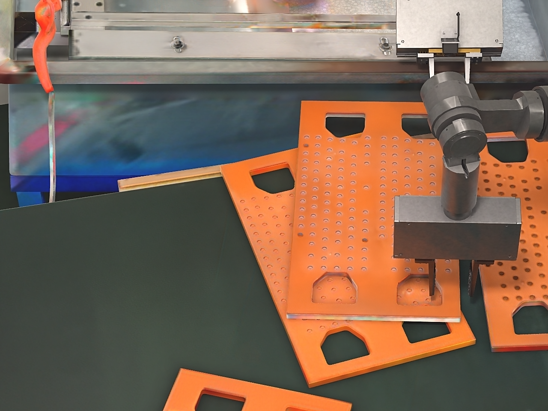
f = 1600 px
> How much distance lies between the orange air blow gun at (42, 38) and point (100, 398), point to point?
0.58 metres
> the depth at the orange air blow gun at (42, 38)?
2.42 metres
> Point (100, 398) — depth?
2.17 metres
> Estimate depth: point (89, 215).
2.42 metres
> Point (55, 126) from the orange perforated plate at (272, 248), distance?
0.47 metres
> Give me the depth of the orange perforated plate at (272, 248).
2.34 metres
